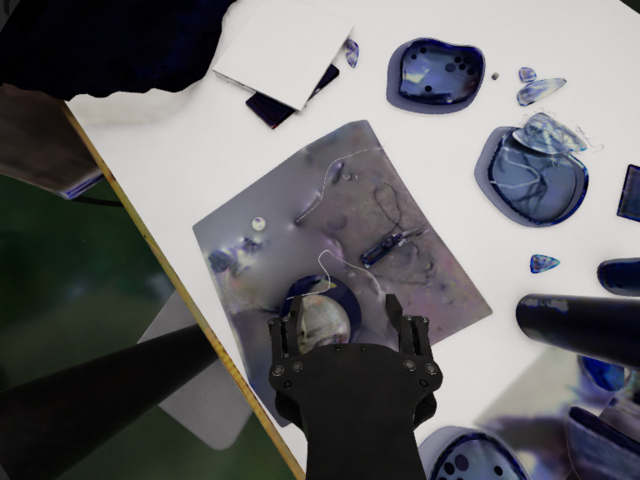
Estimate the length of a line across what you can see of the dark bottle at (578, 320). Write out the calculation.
Physical size ≈ 6.4 cm
Edges: (576, 354), (580, 295)
Size in pixels = √((580 − 576)² + (354 − 295)²) = 59 px
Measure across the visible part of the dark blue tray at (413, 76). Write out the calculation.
Physical size ≈ 16.1 cm
Edges: (387, 68), (480, 86)
Size in pixels = √((480 − 387)² + (86 − 68)²) = 95 px
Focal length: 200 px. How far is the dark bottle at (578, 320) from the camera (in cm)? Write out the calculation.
Distance from the camera = focal length × physical size / size in pixels = 200 × 6.4 / 59 = 21.7 cm
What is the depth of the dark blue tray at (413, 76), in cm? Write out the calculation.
Distance from the camera = focal length × physical size / size in pixels = 200 × 16.1 / 95 = 33.9 cm
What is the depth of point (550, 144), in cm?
31.4
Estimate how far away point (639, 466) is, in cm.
18.8
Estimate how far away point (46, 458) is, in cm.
22.4
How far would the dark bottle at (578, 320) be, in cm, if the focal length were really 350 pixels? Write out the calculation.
Distance from the camera = focal length × physical size / size in pixels = 350 × 6.4 / 59 = 38.0 cm
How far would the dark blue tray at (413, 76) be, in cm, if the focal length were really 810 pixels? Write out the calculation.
Distance from the camera = focal length × physical size / size in pixels = 810 × 16.1 / 95 = 137.3 cm
